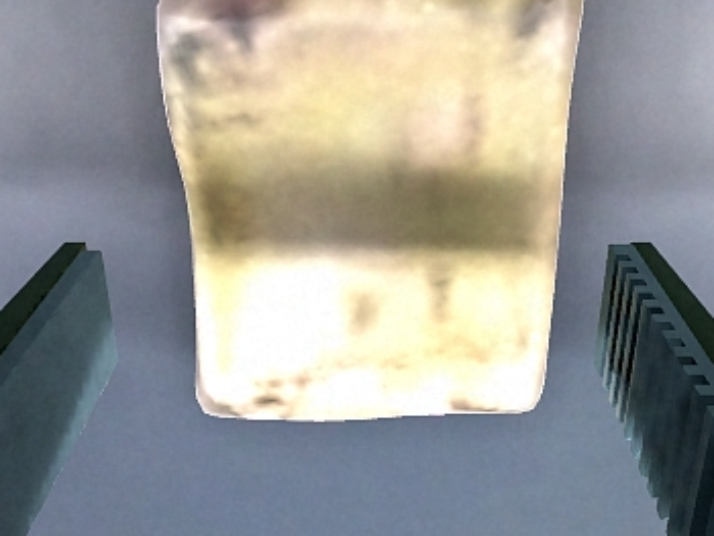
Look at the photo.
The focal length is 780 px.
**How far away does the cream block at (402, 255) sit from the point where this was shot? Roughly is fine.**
About 15 cm.

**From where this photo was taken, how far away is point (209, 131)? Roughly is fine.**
About 14 cm.

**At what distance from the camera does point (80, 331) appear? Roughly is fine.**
About 12 cm.

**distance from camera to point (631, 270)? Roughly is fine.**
About 12 cm.

